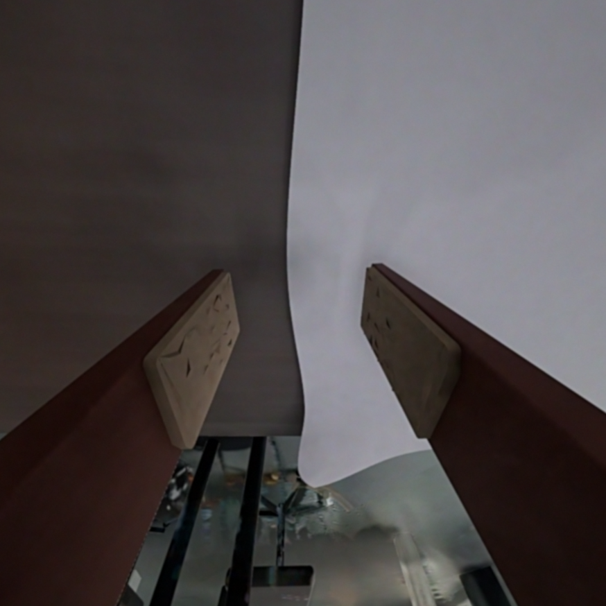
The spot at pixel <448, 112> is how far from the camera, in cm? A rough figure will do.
about 6 centimetres

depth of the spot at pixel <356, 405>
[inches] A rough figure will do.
about 5 inches

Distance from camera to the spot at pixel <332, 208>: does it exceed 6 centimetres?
yep

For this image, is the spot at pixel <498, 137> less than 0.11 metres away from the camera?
yep

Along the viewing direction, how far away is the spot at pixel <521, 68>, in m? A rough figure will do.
about 0.06 metres

